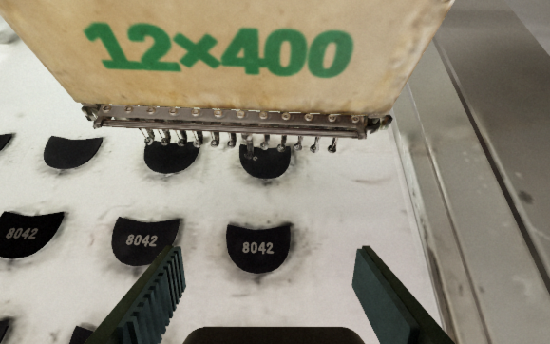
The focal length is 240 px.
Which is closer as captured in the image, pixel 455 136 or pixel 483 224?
pixel 483 224

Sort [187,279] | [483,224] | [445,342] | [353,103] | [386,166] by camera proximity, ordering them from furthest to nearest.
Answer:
[386,166] → [483,224] → [187,279] → [353,103] → [445,342]

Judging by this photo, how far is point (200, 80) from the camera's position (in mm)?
142

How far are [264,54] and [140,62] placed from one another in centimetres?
6.9

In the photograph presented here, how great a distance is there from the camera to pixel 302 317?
0.535ft

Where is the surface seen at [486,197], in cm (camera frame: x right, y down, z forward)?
(18.0, 2.4, 21.0)

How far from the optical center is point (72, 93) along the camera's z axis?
15.3 centimetres

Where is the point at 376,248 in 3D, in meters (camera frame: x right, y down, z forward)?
(0.083, 0.064, 0.194)

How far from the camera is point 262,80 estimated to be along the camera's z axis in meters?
0.141

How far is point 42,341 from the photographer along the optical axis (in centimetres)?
14.7

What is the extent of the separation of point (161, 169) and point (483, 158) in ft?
0.997

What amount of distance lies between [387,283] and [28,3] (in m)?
0.197

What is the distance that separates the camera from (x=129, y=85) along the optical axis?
0.146m

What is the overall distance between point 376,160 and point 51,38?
0.829ft

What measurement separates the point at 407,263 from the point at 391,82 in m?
0.138

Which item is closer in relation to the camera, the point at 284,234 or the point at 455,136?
the point at 284,234

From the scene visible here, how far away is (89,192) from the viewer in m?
0.212

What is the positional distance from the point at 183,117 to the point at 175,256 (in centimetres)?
9.4

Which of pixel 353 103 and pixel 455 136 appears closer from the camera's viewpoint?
pixel 353 103

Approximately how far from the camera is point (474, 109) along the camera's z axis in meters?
0.265

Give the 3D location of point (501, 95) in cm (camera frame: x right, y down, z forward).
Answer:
(24.3, -8.0, 27.8)

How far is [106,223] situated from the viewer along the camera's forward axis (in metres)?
0.196

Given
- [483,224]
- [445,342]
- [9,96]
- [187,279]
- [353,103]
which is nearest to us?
[445,342]
